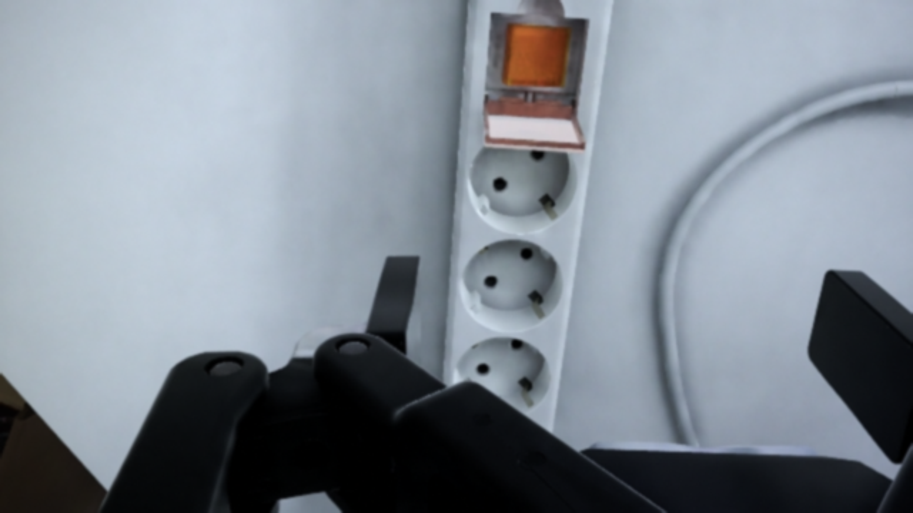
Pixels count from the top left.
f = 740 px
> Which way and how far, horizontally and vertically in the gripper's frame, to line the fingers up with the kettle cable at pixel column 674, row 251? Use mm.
The in-plane displacement from the gripper axis to the kettle cable at pixel column 674, row 251 amounts to 56 mm right and 51 mm down.
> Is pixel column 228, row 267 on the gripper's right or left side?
Hmm, left.
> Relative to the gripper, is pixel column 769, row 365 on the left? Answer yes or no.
No
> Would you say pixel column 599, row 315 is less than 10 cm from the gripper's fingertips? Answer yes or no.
No
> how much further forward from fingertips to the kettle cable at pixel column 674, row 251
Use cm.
Roughly 13.8 cm.
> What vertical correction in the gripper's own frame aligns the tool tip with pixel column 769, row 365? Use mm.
The TCP, moving up or down in gripper coordinates to center on pixel column 769, row 365, needs to go 112 mm down.
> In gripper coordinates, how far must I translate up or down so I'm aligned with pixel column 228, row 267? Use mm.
The up/down offset of pixel column 228, row 267 from the tool axis, in the gripper frame, is 62 mm down.
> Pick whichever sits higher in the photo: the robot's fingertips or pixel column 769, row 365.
In the photo, the robot's fingertips appear higher than pixel column 769, row 365.
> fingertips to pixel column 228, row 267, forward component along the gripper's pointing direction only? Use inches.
Approximately 5.6 in.
